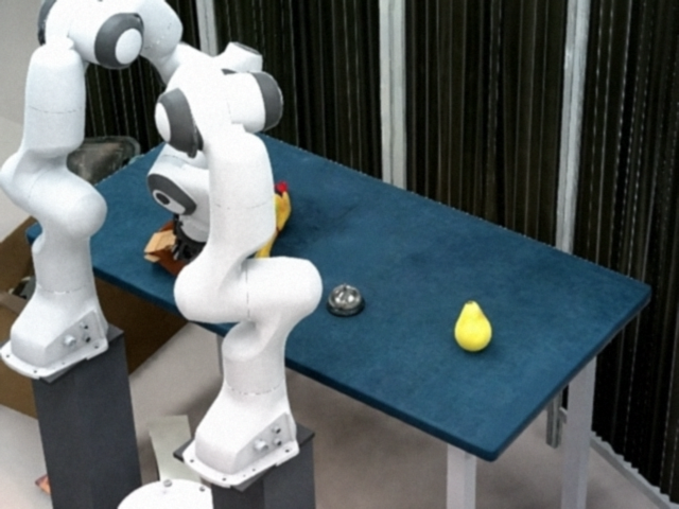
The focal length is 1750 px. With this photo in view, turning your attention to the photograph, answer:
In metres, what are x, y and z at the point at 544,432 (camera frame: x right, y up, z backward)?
(0.508, -0.440, -4.324)

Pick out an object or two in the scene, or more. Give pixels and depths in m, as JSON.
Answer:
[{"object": "silver dome call bell", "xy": [346, 300], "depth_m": 3.537}]

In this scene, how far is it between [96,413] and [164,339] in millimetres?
1086

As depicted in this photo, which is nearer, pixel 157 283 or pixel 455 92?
pixel 157 283

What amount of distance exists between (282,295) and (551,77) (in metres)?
1.02

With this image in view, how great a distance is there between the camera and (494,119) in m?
3.91

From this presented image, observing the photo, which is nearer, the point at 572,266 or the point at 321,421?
the point at 572,266

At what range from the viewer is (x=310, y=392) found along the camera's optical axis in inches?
176.03

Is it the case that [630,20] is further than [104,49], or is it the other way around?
[630,20]

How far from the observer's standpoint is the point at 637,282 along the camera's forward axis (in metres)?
3.61

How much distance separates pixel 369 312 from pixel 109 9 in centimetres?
82.5

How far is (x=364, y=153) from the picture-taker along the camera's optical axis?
423.0cm

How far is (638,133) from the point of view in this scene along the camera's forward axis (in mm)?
3572

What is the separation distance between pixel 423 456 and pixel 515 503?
0.27 m

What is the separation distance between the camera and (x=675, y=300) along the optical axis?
143.93 inches

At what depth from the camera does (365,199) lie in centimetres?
389.1

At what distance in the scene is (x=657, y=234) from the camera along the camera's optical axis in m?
3.62

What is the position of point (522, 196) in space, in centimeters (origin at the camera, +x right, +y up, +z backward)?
(41.5, 13.1, -396.7)
